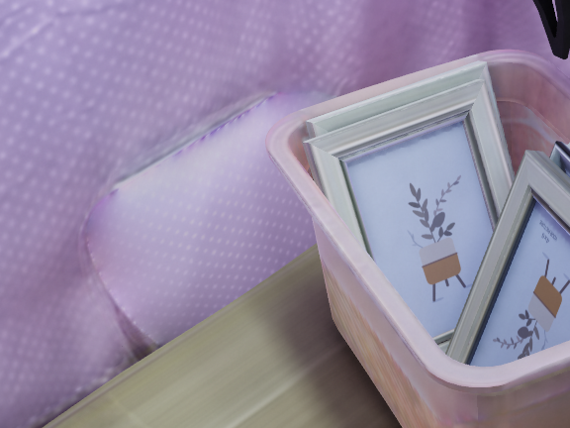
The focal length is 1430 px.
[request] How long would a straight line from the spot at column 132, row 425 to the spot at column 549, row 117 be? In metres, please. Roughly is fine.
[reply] 0.38
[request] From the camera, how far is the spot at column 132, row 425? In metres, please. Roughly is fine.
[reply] 1.05
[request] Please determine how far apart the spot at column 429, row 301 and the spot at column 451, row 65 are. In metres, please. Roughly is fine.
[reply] 0.18
